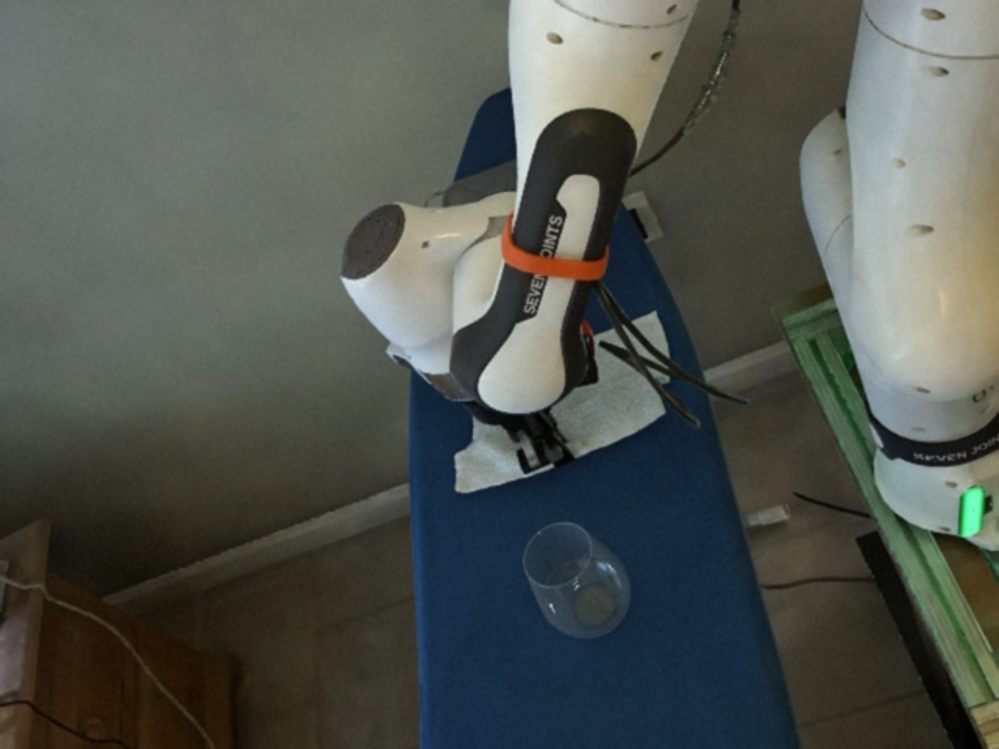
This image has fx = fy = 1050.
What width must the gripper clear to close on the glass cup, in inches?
approximately 3.4 inches
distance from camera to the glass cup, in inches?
approximately 36.7 inches
